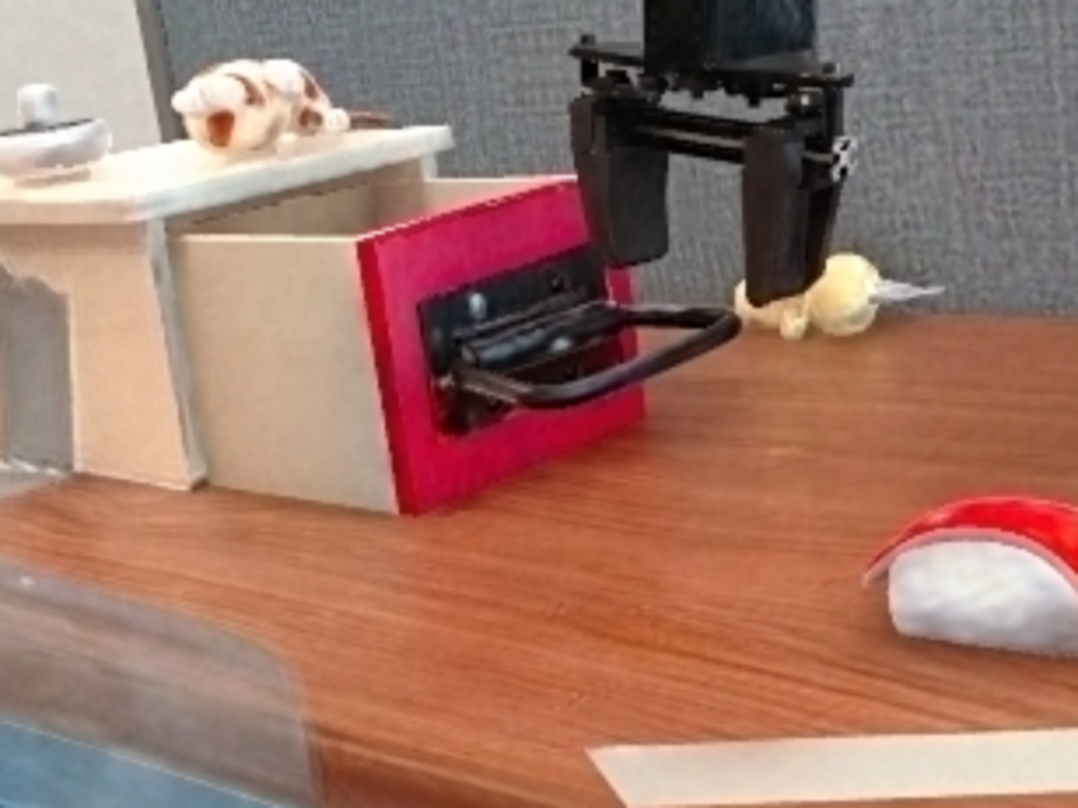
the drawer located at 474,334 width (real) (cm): 16
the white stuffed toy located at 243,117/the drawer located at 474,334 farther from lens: white stuffed toy
